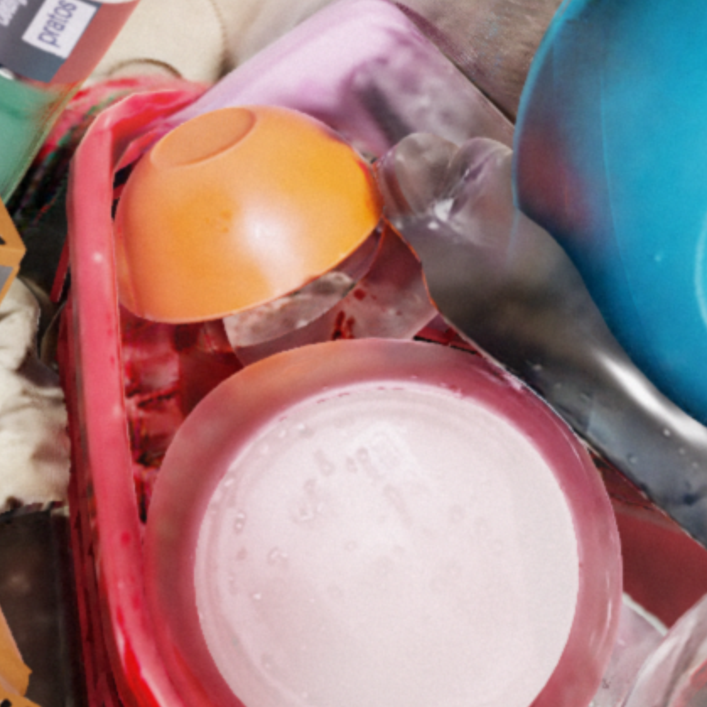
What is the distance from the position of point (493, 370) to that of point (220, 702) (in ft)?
0.504

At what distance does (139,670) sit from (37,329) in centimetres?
25.8

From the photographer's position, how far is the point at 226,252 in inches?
40.80

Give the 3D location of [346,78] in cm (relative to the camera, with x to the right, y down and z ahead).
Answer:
(-0.3, -11.8, 112.9)

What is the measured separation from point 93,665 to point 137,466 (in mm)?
121

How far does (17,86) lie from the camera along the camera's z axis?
1009mm

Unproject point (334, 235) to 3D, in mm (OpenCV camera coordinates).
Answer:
(-7, -47, 1046)

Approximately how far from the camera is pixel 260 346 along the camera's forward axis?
112.3 cm

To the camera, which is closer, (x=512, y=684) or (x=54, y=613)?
(x=512, y=684)

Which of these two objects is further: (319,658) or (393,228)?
(393,228)

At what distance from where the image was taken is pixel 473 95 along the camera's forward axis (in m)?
1.153

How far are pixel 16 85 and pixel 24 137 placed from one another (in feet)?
0.107

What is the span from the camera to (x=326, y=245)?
41.11 inches

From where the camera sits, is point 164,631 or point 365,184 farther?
point 365,184

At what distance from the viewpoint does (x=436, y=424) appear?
34.68 inches

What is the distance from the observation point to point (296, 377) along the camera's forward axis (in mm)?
909

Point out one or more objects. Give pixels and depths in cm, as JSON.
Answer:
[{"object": "grey container", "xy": [518, 277], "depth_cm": 98.9}, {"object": "orange bowl", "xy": [279, 226], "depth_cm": 103.8}]

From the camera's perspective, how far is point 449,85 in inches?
45.12
